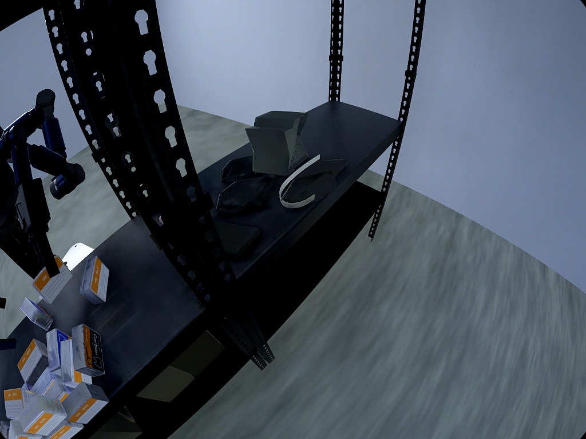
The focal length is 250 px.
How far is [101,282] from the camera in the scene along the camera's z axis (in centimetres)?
40.6

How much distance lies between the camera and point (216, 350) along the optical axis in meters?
0.665

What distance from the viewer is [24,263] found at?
0.612 meters

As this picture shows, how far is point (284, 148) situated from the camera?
594 millimetres

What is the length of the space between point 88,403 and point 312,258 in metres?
0.840

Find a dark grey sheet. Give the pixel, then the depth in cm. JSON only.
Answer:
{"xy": [315, 182], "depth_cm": 59.1}

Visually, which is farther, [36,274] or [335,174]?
[36,274]

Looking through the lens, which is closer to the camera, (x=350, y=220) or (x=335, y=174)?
(x=335, y=174)

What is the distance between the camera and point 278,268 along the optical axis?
3.011 ft

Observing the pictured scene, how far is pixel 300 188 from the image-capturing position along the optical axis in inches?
22.67

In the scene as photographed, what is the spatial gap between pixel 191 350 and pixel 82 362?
0.319m

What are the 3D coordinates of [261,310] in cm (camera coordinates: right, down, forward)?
(-10.6, 30.8, 80.5)

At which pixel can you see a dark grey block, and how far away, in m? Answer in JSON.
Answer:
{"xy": [276, 142], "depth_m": 0.571}

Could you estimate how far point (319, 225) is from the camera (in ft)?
3.460

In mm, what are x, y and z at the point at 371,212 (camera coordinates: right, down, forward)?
(366, -31, 1122)

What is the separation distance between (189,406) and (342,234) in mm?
860

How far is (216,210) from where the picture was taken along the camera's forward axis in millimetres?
552

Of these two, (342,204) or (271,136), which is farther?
(342,204)

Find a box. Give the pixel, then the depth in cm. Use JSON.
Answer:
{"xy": [92, 285], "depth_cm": 37.2}

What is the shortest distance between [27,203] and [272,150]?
551 mm
